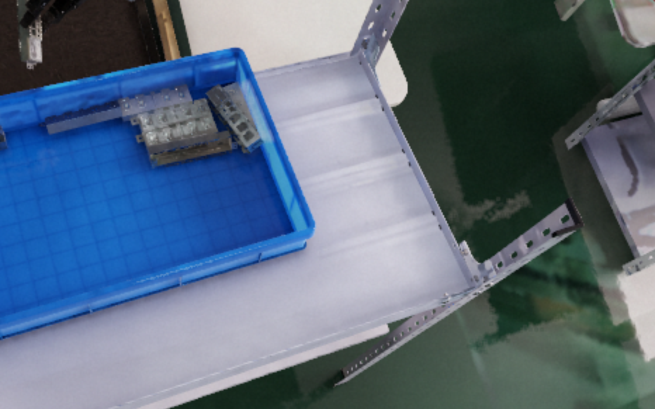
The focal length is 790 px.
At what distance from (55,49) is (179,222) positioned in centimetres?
61.1

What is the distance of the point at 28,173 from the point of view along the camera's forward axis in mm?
1197

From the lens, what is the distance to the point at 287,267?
1.191 meters

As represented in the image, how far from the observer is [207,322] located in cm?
113.4

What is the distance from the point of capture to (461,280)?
1222mm

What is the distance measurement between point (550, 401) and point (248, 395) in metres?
0.850

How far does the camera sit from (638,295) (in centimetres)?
241.0

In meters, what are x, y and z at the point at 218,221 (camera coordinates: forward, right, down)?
(1.205, -0.165, 0.025)

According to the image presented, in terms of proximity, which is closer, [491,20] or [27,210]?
[27,210]

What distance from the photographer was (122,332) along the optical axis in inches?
43.73

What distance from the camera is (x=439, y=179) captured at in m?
2.417

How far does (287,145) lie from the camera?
129.2 centimetres

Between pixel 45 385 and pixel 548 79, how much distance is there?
6.647 feet

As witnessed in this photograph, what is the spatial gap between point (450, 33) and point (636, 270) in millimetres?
956

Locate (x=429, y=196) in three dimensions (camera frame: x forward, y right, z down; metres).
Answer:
(1.268, 0.163, -0.014)

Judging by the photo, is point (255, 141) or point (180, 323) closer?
point (180, 323)

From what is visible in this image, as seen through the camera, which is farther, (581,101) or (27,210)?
(581,101)
